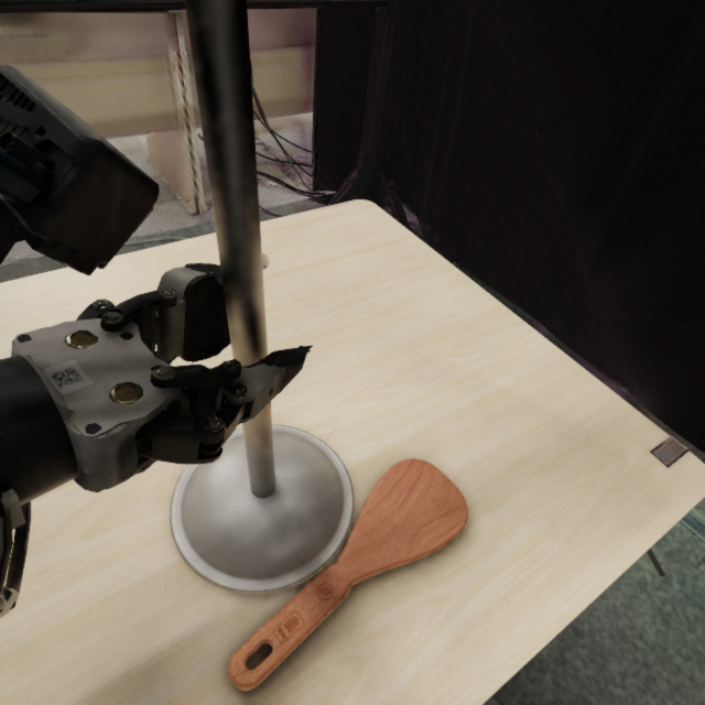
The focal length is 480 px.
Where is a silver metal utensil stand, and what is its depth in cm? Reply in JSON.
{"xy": [260, 548], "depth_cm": 35.7}
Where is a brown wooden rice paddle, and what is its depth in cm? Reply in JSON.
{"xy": [422, 514], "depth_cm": 39.4}
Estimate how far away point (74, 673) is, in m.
0.303
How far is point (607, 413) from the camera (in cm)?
50.4
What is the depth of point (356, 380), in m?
0.503
